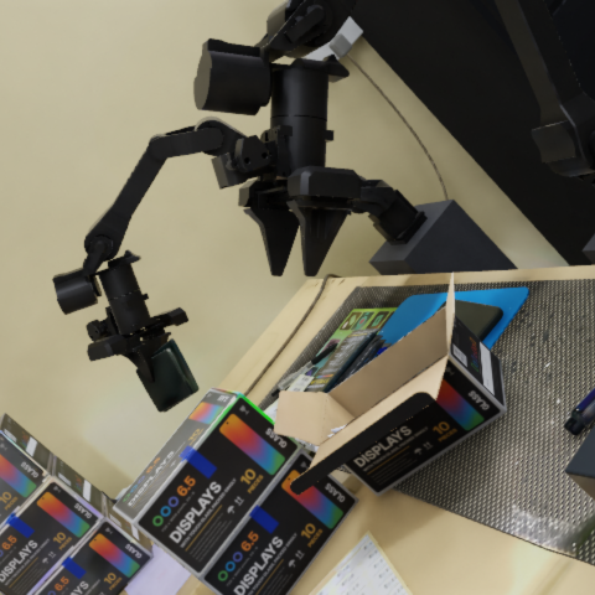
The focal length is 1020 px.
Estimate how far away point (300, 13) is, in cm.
98.3
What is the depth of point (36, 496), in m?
1.49
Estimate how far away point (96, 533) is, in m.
1.52
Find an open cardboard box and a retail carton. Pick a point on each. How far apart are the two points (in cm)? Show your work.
Open cardboard box: at (476, 379), depth: about 108.6 cm
Retail carton: at (65, 512), depth: about 150.2 cm
Offset in the image plane: about 59.5 cm
Depth offset = 150.2 - 108.6 = 41.6 cm
Total distance = sqrt(offset in the image plane^2 + depth offset^2) = sqrt(59.5^2 + 41.6^2) = 72.6 cm
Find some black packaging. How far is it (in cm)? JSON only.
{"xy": [345, 351], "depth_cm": 140.9}
